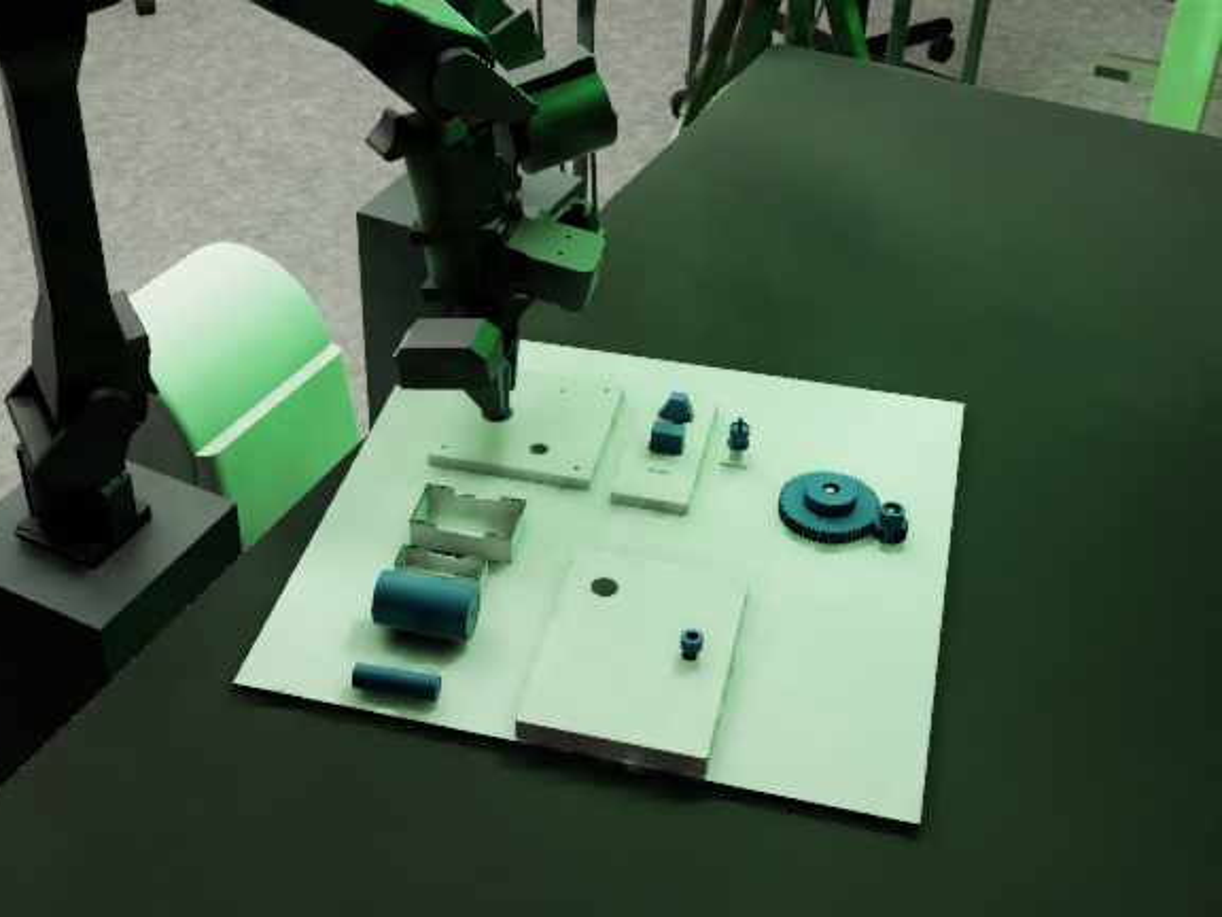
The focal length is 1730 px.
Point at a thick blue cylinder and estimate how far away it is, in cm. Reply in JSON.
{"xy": [421, 595], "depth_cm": 99.9}
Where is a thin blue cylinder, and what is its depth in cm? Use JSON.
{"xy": [387, 676], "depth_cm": 97.2}
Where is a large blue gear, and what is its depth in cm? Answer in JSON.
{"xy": [839, 514], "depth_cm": 107.1}
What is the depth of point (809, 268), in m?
1.336
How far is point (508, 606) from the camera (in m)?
1.035
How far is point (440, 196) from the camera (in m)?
1.054
